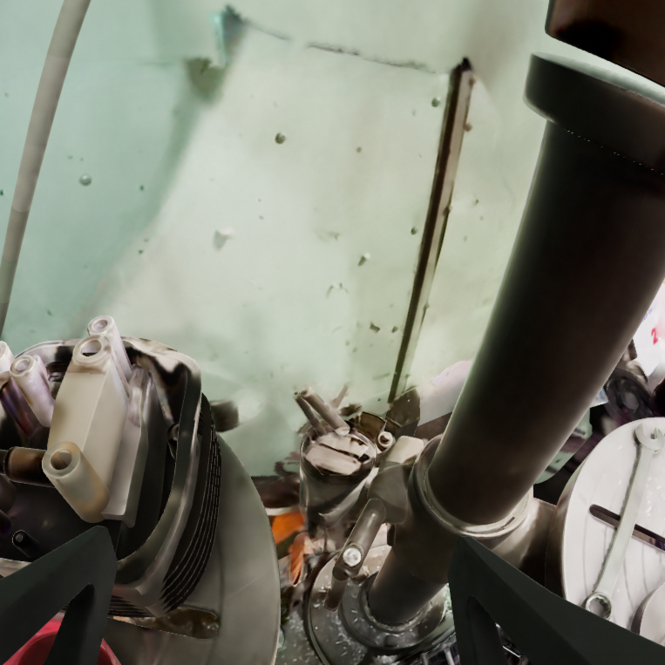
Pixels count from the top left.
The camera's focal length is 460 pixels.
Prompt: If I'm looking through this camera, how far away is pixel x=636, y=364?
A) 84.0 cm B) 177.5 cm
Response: A

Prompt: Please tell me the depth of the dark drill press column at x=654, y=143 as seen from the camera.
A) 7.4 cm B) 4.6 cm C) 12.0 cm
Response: C

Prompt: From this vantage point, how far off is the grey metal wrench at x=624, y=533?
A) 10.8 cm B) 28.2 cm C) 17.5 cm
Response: B

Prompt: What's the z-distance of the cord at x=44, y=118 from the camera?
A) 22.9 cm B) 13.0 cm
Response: B

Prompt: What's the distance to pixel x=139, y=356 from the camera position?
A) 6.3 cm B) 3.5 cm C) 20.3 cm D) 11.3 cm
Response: C

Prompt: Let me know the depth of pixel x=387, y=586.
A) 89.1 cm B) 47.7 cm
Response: B

